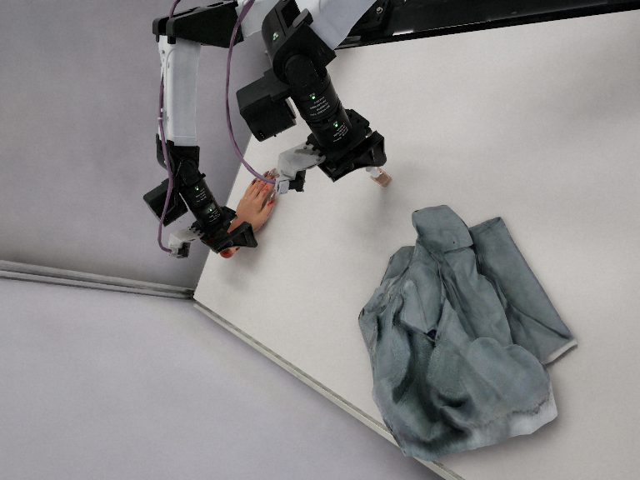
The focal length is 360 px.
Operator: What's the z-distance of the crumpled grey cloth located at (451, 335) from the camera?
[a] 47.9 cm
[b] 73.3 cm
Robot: [a] 47.9 cm
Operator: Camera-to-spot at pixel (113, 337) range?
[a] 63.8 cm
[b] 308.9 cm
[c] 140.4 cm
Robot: [a] 63.8 cm
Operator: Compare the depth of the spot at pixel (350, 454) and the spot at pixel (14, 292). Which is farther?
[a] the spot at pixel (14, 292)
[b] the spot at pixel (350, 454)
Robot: [a] the spot at pixel (14, 292)
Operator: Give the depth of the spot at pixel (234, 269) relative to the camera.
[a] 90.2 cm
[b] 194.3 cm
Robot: [a] 90.2 cm
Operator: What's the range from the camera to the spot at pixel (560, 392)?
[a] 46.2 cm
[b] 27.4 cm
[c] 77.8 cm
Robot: [a] 46.2 cm
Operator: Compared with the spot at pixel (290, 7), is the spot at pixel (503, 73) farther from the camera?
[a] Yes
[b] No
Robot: [a] Yes
